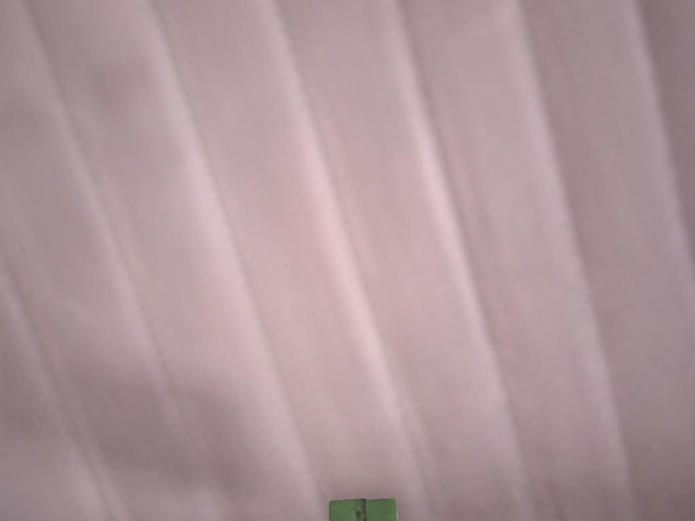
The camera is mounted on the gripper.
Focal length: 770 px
From the lens, the point at column 527, row 260 is about 16.3cm away.
The estimated depth of the point at column 53, row 209 from the camera is 15.6cm.
The distance from the point at column 472, row 338 to the point at column 337, row 196 is 4.3cm.
The point at column 482, row 317 appears at a camera distance of 16.7cm.
